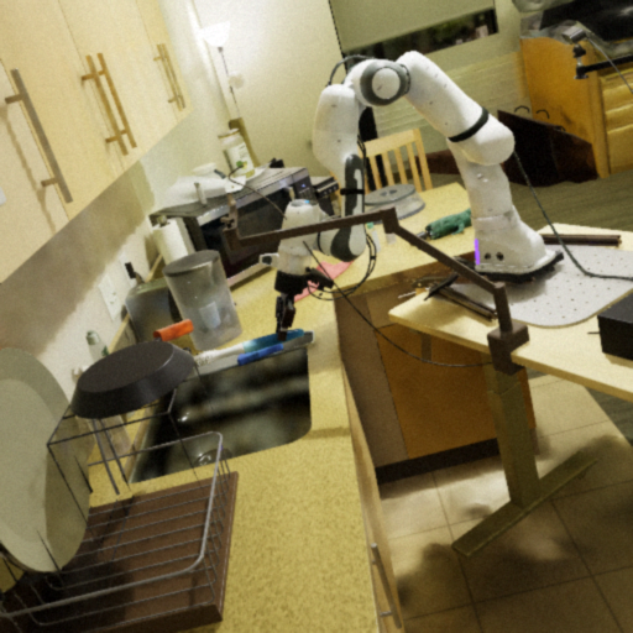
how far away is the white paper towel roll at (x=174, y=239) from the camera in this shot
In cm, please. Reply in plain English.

237 cm or so.

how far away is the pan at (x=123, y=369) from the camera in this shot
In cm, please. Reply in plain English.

124 cm or so.

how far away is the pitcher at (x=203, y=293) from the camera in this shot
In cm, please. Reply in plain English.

200 cm or so.

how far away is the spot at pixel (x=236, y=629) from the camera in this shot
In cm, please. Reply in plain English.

108 cm or so.

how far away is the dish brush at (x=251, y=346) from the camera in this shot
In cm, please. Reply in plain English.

181 cm or so.

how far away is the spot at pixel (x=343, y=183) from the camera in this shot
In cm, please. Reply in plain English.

173 cm or so.

